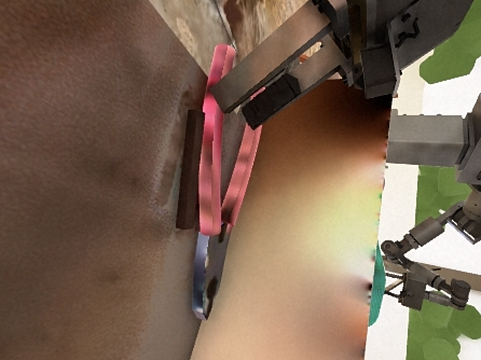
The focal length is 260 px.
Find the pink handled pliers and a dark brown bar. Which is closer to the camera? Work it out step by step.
Pink handled pliers: pixel (209, 260), depth ≈ 20.1 cm
Dark brown bar: pixel (187, 191), depth ≈ 17.7 cm
Compare the depths: 17.7 < 20.1
Closer: dark brown bar
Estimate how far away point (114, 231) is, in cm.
14.0
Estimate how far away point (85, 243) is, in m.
0.13
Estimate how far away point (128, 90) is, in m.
0.14
